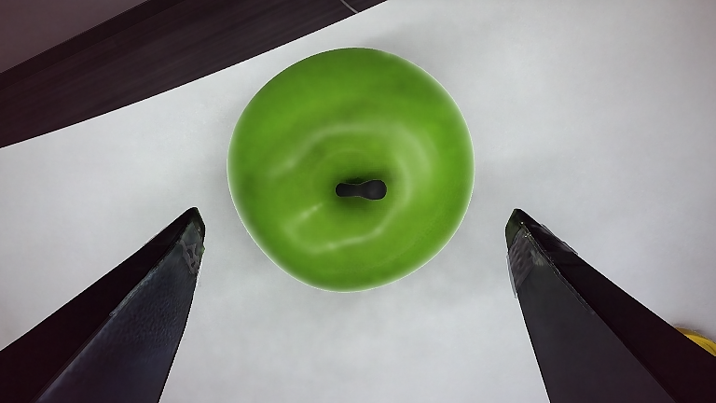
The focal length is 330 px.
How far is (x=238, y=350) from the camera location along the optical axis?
18.1cm

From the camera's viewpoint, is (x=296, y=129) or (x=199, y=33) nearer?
(x=296, y=129)

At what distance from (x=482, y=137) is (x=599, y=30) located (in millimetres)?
64

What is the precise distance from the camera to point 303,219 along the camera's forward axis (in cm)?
9.1

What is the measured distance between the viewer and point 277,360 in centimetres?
18.3

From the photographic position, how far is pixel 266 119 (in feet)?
0.280

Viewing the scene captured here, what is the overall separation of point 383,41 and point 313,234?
0.315 feet

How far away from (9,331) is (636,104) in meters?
0.332

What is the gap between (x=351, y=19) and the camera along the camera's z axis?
0.461 feet

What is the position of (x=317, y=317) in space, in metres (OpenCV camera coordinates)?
(-0.021, 0.061, 0.176)

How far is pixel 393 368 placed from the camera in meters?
0.184

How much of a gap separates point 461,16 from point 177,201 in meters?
0.153

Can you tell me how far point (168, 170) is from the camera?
6.16 inches

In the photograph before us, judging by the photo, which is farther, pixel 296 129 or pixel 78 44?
pixel 78 44

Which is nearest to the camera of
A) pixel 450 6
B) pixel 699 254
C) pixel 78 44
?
pixel 450 6

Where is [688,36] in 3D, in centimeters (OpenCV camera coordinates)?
(14.1, -7.0, 14.2)

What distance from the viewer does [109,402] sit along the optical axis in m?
0.066
